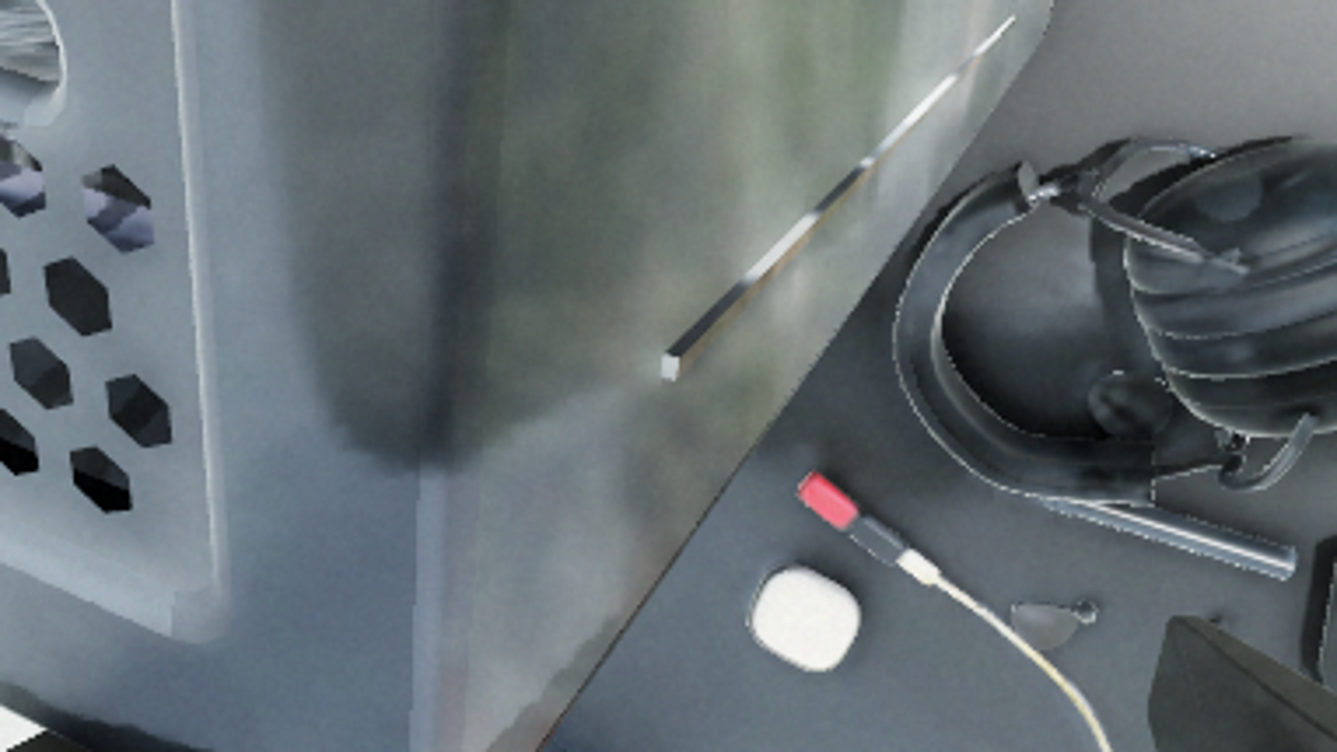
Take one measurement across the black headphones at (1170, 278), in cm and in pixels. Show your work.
Physical size ≈ 14.5 cm
Opposite edges: (1155, 136), (1191, 471)
Apparent size = √((1191 − 1155)² + (471 − 136)²) = 337 px
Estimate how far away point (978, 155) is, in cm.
48.3
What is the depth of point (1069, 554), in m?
0.542
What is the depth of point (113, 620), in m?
0.069
